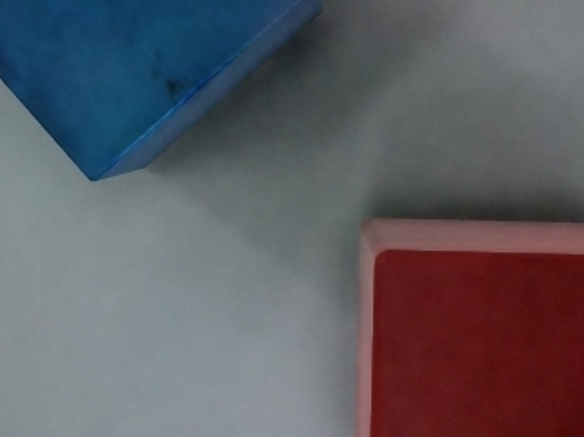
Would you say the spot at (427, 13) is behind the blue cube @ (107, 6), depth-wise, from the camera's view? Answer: yep
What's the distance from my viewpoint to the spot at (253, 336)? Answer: It's about 218 mm away.
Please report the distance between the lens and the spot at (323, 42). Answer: Its depth is about 212 mm.
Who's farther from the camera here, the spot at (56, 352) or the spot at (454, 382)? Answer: I think the spot at (56, 352).
